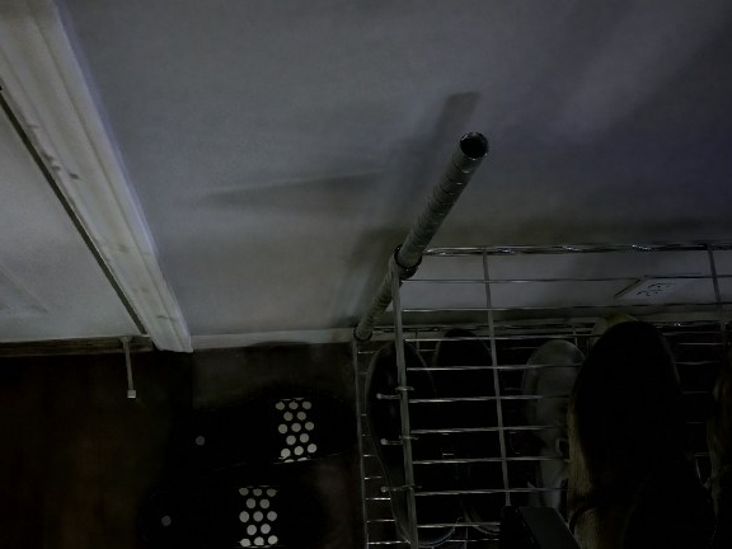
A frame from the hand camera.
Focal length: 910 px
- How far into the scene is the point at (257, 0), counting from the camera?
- Its depth is about 21 inches.
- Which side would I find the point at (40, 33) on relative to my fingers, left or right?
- Should be left.
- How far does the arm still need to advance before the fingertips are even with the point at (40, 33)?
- Around 16 inches to go.
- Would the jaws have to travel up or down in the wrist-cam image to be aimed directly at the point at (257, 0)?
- In the picture, up.
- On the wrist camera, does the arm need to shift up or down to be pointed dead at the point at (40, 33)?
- Head up to aim at the point at (40, 33).
